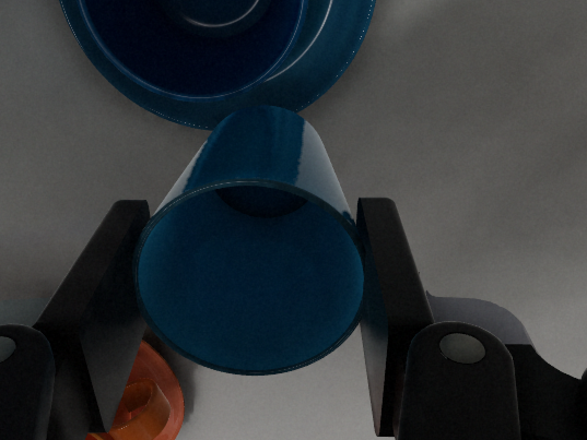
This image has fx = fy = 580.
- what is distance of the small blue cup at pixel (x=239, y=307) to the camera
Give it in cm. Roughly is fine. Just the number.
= 12
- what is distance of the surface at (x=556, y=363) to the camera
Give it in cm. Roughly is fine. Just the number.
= 26
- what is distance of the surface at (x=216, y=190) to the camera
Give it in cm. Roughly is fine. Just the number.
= 15
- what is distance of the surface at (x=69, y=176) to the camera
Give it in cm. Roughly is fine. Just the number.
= 22
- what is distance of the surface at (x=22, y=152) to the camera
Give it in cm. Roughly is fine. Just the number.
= 21
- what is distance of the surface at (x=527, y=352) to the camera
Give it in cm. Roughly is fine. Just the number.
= 7
